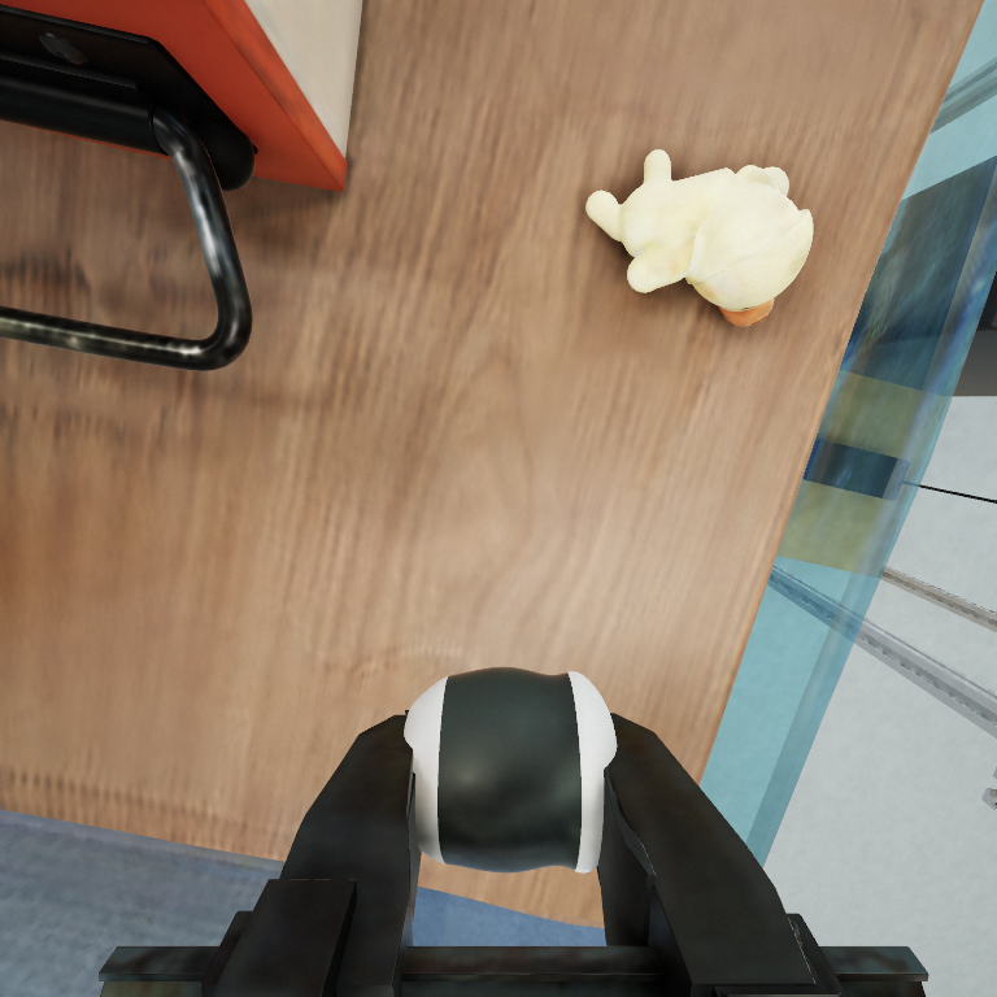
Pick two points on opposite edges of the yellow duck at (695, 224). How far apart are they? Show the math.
True span ~ 6.4 cm
Edges: (596, 190), (804, 262)
Span in pixels = sqrt((804 - 596)**2 + (262 - 190)**2) = 220 px
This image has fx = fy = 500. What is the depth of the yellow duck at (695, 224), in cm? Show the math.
Depth = focal length * true span / span in pixels = 500 * 6.4 / 220 = 14.5 cm
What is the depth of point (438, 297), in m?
0.170
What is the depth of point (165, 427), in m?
0.176
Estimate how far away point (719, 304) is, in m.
0.157
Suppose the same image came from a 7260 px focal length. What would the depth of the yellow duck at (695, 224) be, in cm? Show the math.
Depth = focal length * true span / span in pixels = 7260 * 6.4 / 220 = 211.2 cm
